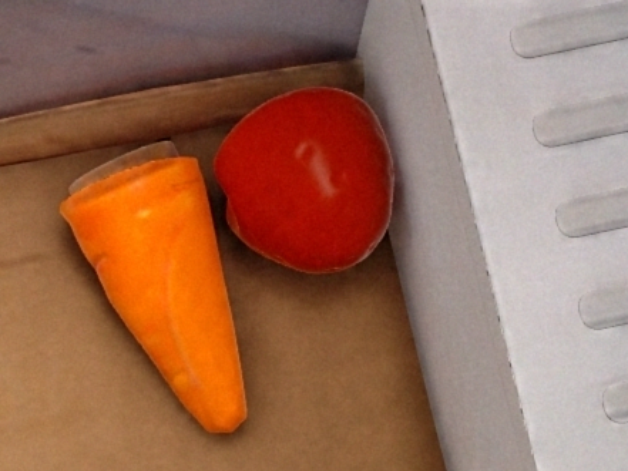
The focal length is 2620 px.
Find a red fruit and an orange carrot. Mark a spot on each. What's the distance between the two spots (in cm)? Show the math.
Red fruit: at (332, 194), depth: about 55.2 cm
Orange carrot: at (137, 253), depth: about 55.8 cm
Difference in the image plane: about 4.3 cm
Depth difference = 55.8 - 55.2 = 0.6 cm
Distance = sqrt(difference in the image plane^2 + depth difference^2) = sqrt(4.3^2 + 0.6^2) = 4.3 cm
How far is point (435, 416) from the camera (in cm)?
58.5
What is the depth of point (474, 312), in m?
0.508
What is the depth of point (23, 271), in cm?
58.2
